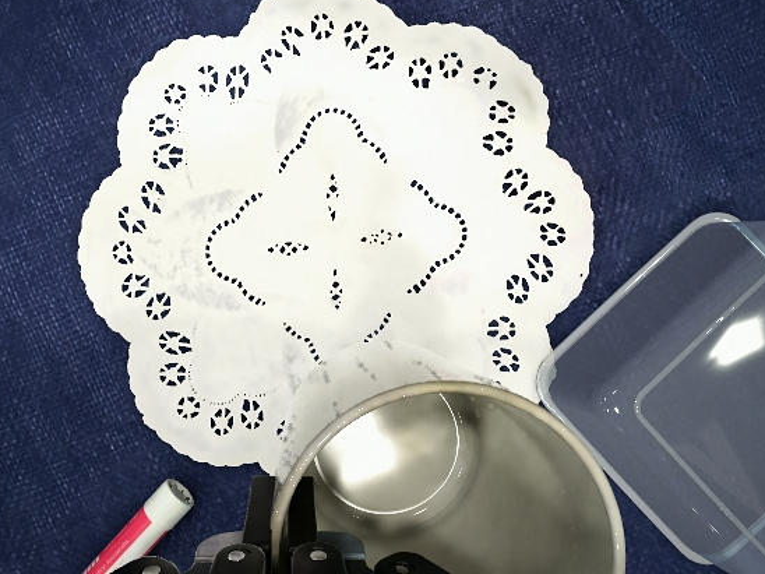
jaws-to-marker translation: 0.076 m to the left, 0.082 m down and 0.118 m forward
